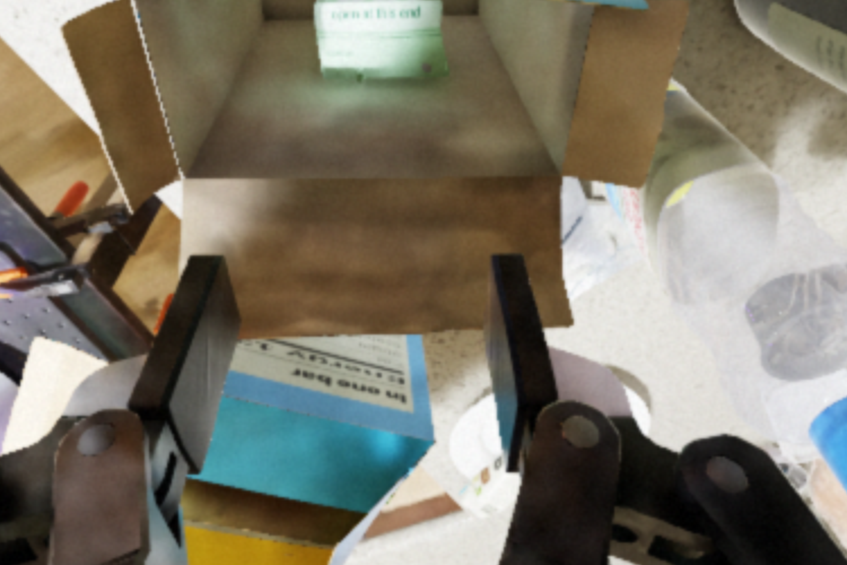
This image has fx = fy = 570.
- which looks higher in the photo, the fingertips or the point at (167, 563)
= the fingertips
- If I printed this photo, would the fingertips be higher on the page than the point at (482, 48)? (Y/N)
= N
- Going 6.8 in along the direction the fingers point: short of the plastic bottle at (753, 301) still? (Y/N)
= N
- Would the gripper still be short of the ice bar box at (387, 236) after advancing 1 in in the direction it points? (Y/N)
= Y
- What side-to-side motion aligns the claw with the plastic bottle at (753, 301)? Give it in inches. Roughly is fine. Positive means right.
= +6
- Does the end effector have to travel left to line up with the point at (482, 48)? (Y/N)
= N
